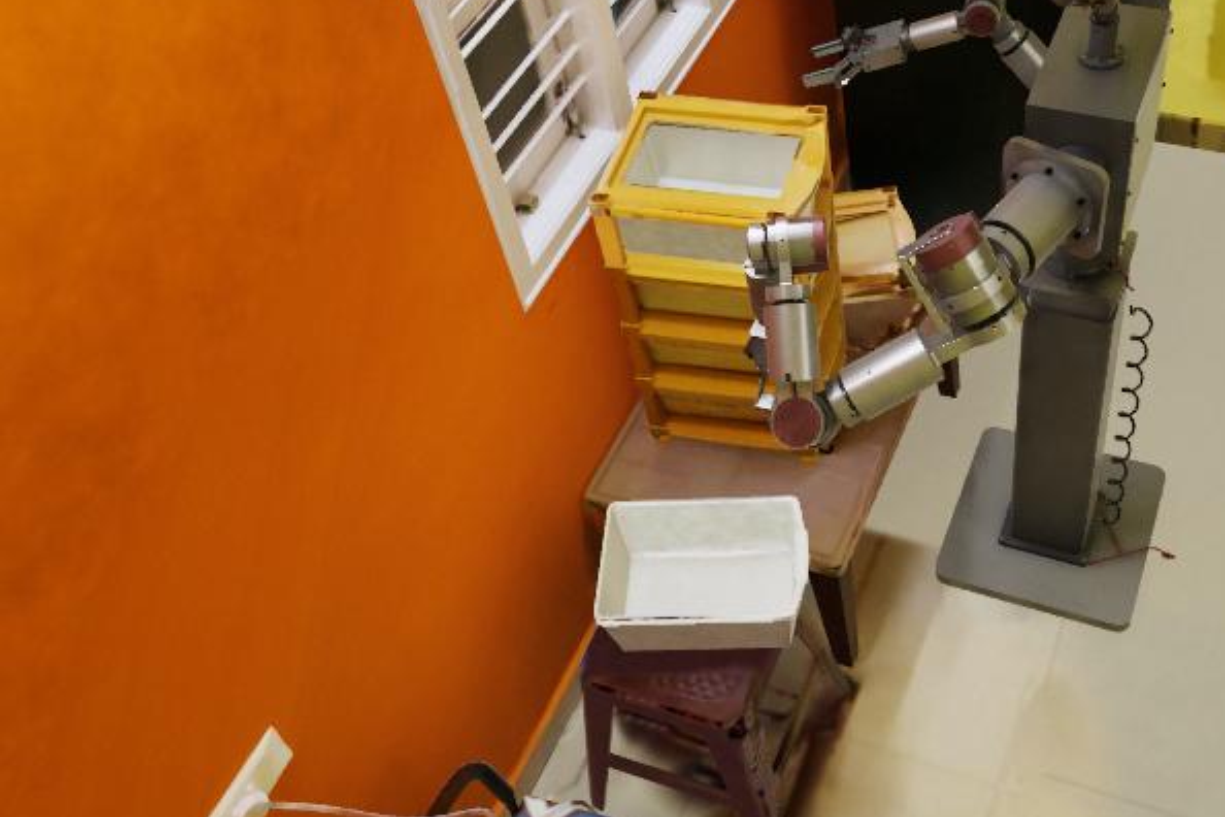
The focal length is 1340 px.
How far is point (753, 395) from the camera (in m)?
2.481
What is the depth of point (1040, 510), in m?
2.768
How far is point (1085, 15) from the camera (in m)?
2.058
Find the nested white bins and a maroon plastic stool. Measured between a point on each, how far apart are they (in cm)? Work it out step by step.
Nested white bins: pixel (718, 541), depth ≈ 240.8 cm
Maroon plastic stool: pixel (718, 698), depth ≈ 224.7 cm
Difference in the image plane ≈ 23.9 cm
Depth difference = 240.8 - 224.7 = 16.1 cm
Straight-line distance = √(difference in the image plane² + depth difference²) = √(23.9² + 16.1²) = 28.8 cm
